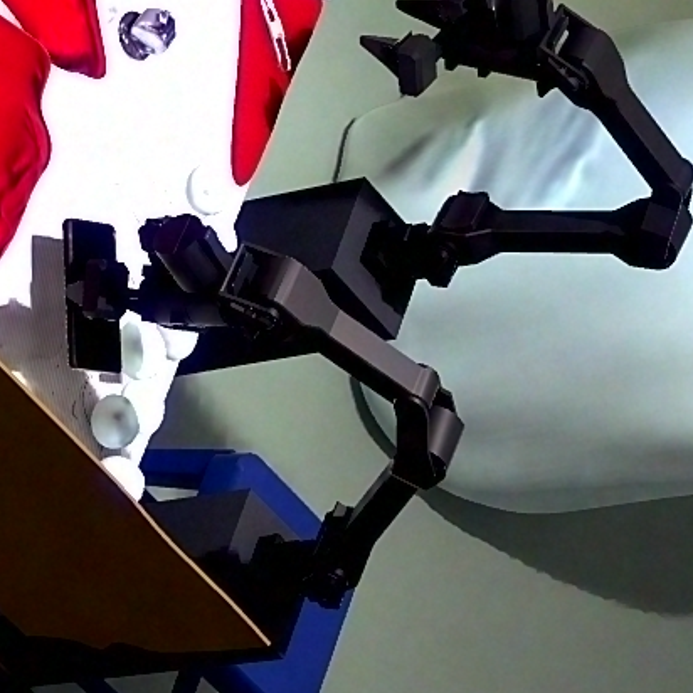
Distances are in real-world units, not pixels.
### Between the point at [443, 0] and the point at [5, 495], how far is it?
0.78 meters

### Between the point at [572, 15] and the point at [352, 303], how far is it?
0.51 meters

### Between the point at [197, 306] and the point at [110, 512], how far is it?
0.25 meters

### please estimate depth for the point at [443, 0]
4.48 meters

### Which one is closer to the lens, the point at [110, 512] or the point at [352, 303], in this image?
the point at [110, 512]

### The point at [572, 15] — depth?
4.50 meters

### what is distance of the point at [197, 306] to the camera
4.21 meters

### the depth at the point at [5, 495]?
4.14 meters

